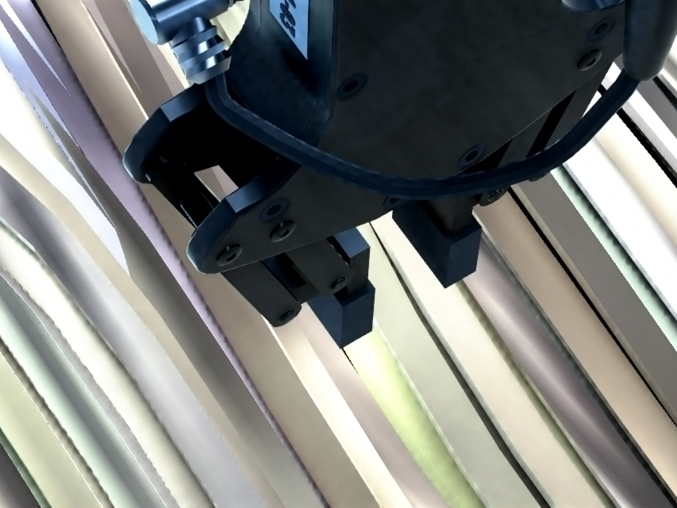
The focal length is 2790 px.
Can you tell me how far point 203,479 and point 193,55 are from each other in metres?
0.170

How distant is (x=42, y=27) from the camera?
1.963ft

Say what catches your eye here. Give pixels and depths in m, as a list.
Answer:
- pale beige strip (602,172): 0.573 m

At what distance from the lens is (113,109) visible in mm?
584

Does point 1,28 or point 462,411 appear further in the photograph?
point 1,28

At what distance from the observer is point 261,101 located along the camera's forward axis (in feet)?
1.423

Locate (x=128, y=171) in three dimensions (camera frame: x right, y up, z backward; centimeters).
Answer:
(-3.3, 1.3, -44.6)

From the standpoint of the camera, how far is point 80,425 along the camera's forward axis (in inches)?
21.65

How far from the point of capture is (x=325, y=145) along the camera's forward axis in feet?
1.407

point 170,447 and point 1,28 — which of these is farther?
point 1,28

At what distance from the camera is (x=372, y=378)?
1.827 feet

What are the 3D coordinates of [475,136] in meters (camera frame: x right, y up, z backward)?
(0.023, 0.019, -0.459)

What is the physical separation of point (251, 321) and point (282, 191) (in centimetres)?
12.7

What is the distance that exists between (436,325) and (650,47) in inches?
8.03

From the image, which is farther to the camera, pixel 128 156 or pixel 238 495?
pixel 238 495

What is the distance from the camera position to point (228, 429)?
54.8cm

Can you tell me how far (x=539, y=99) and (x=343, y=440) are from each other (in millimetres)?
109

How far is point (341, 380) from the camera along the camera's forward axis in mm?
552
